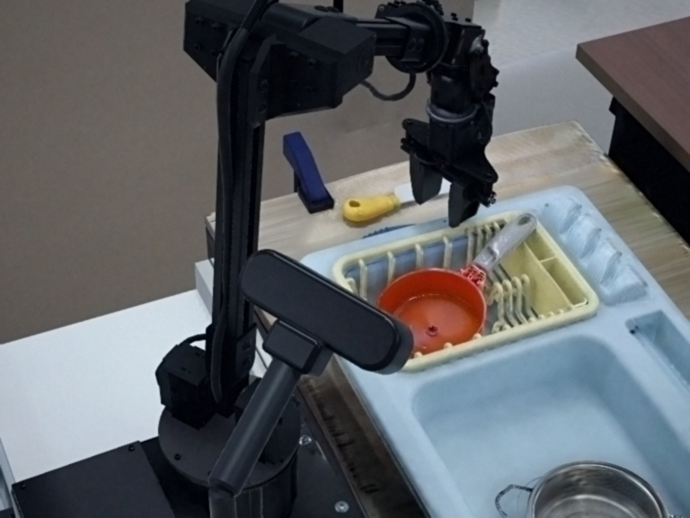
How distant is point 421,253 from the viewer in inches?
43.82

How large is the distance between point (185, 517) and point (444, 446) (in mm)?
225

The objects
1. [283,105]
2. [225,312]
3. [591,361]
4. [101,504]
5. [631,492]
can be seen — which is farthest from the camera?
[591,361]

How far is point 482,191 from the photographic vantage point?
1.083 meters

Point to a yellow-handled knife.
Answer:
[363,209]

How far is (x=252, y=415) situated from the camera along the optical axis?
62.3 cm

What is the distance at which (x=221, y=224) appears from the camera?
0.822 metres

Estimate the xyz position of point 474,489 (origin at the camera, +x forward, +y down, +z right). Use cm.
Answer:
(101.8, 17.3, 9.8)

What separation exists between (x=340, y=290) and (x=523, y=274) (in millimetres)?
494

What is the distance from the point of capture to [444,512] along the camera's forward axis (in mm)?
929

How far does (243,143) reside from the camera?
77.9 cm

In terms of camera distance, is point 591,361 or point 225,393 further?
point 591,361

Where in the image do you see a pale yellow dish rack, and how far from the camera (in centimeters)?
[542,272], 109.9 centimeters

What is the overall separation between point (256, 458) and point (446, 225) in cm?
55.5

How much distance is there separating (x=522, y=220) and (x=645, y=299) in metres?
0.123

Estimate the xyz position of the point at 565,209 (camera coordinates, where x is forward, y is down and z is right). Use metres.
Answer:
(1.136, -0.041, 0.185)

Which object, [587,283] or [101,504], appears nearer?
[101,504]

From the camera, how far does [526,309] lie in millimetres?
1119

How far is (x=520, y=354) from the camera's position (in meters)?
1.043
